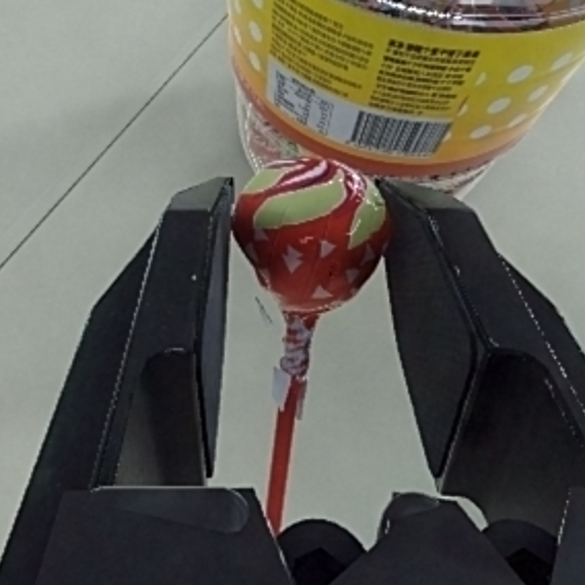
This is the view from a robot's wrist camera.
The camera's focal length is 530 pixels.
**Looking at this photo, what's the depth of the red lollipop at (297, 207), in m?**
Around 0.081 m.

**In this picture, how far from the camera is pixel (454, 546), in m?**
Roughly 0.028 m from the viewpoint.

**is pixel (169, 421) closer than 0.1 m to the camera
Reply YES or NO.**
YES

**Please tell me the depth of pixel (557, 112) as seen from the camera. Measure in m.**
0.321 m, roughly.

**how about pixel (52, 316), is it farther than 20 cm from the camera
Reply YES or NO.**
YES

